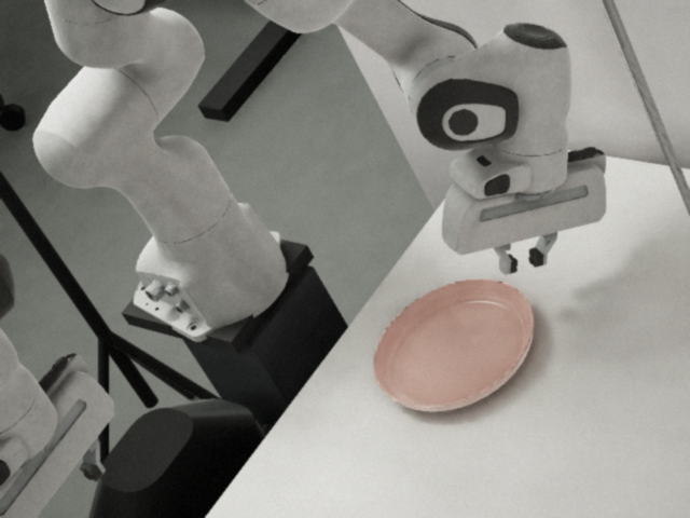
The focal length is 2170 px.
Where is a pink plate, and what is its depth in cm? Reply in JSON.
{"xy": [437, 350], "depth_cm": 255.8}
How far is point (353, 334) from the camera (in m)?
2.646
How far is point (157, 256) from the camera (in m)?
2.720
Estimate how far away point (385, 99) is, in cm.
286.6
